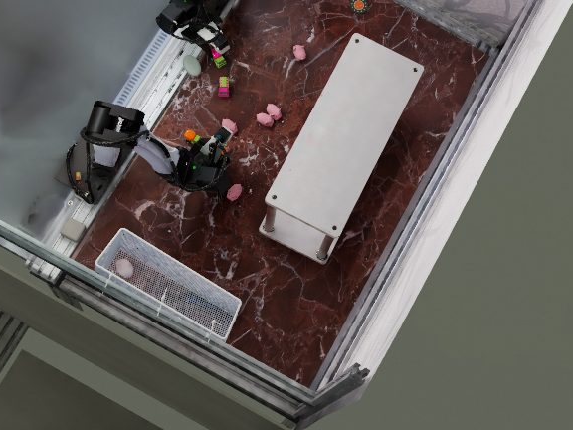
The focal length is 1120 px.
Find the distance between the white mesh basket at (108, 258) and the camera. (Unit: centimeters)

Close to 268 centimetres.

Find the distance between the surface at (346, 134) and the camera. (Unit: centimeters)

Close to 272 centimetres.

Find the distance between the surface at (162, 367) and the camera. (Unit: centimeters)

Close to 211 centimetres.

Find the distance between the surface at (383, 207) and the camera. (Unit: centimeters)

Close to 305 centimetres.

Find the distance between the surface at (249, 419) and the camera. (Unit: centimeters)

Close to 215 centimetres.

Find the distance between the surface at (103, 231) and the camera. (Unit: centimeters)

Close to 297 centimetres.

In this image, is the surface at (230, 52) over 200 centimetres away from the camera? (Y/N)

Y

